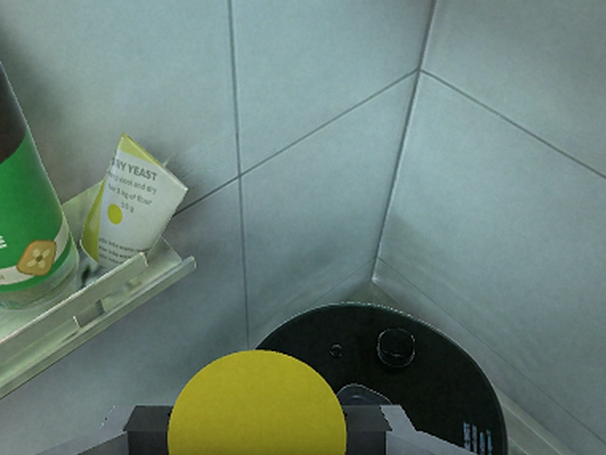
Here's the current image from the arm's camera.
[request] depth from camera for the sachet at [121, 198]
Options: 0.682 m | 1.439 m | 0.323 m
[reply] 0.323 m
[request] Camera-to-point at [326, 163] range?
Options: 0.588 m | 1.123 m
[reply] 0.588 m
[request] Can you tell how far the point at [267, 451] is from the camera?
Options: 0.230 m | 0.434 m | 0.122 m | 0.065 m
[reply] 0.122 m
[request] Which is nearer in depth, the point at [11, 302] or the point at [496, 259]?
Options: the point at [11, 302] | the point at [496, 259]
[reply] the point at [11, 302]
[request] depth from camera for the point at [232, 337]
Options: 0.675 m | 0.251 m | 0.411 m | 0.153 m
[reply] 0.675 m
[request] distance from camera to the point at [447, 428]?
Options: 0.100 m | 0.535 m | 0.306 m | 0.175 m
[reply] 0.535 m
[request] Depth to the point at [327, 64], please.
Options: 1.059 m | 0.494 m
[reply] 0.494 m
